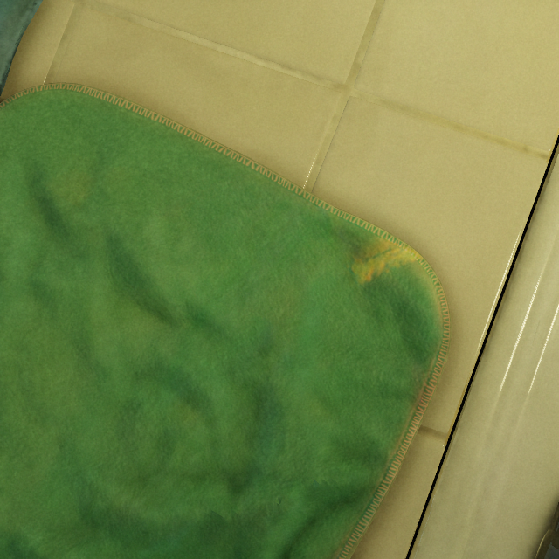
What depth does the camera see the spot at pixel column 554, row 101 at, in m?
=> About 0.434 meters
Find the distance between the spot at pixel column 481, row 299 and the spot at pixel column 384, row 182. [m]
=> About 0.057 meters
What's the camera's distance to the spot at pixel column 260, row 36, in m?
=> About 0.447 meters
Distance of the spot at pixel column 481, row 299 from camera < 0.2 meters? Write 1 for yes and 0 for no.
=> 0
